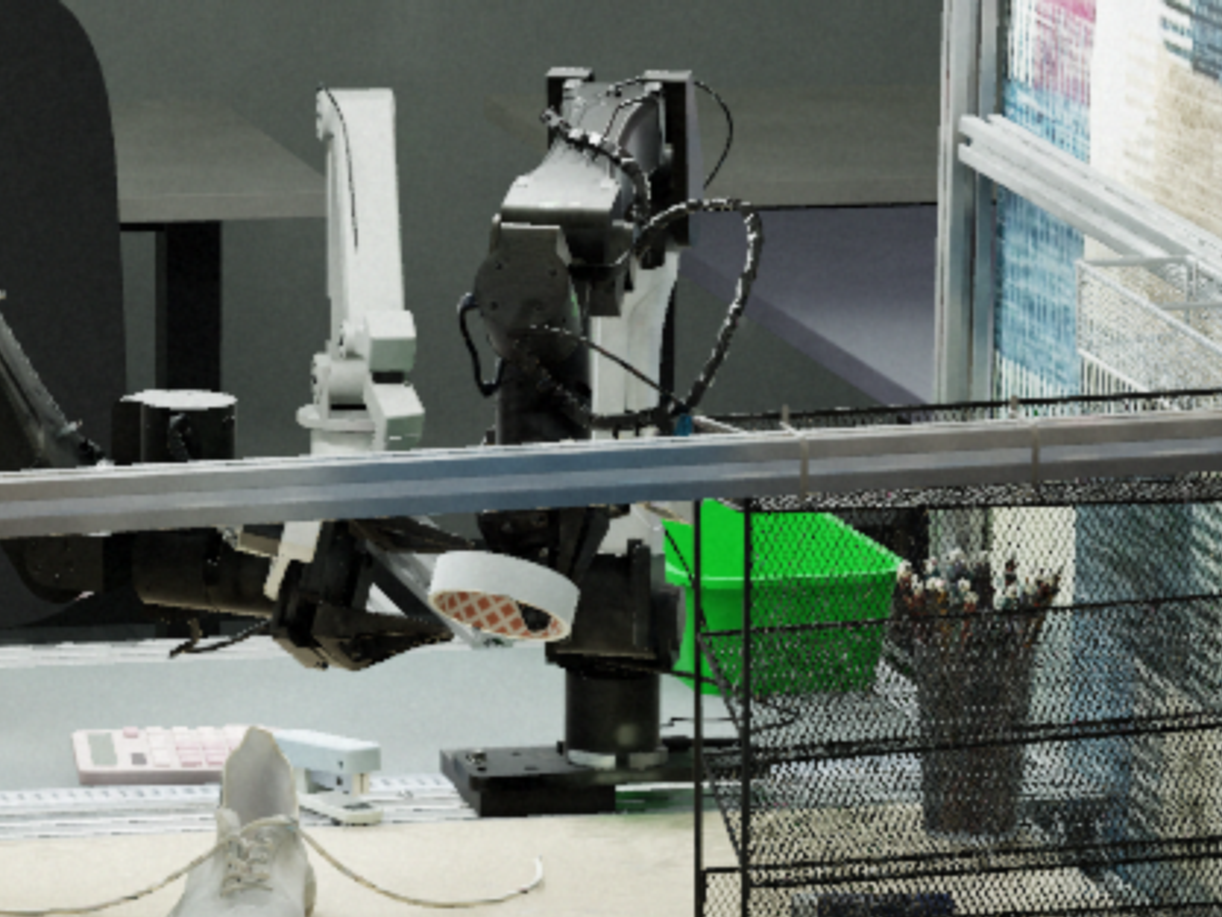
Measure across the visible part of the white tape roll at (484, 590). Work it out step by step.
Real span ≈ 8.5 cm
Edges: (433, 578), (573, 613)
Apparent span = √((573 - 433)² + (613 - 578)²) = 144 px
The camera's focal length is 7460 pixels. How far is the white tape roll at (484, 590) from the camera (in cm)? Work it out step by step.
Depth = focal length × real span / apparent span = 7460 × 8.5 / 144 = 440.3 cm
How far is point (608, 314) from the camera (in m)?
4.531
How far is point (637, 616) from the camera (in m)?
4.761
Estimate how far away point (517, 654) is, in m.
5.281
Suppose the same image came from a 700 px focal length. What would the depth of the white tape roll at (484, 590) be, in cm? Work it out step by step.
Depth = focal length × real span / apparent span = 700 × 8.5 / 144 = 41.3 cm
